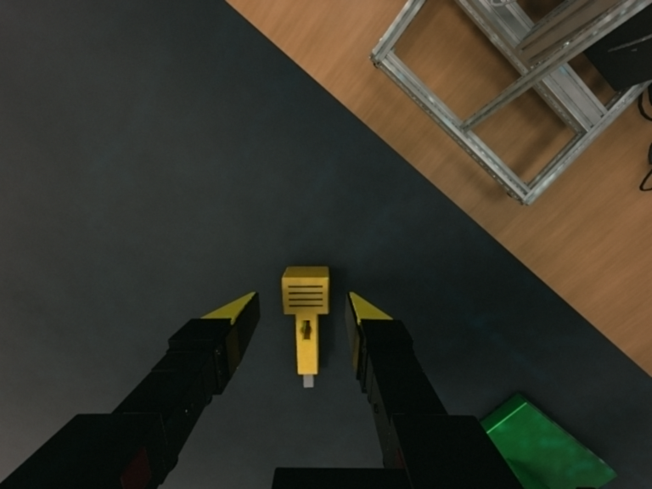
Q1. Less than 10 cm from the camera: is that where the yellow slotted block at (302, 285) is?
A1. No

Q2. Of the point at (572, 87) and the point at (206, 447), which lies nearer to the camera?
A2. The point at (206, 447)

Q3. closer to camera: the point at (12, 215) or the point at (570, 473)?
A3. The point at (12, 215)

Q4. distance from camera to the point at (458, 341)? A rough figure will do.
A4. About 17 cm

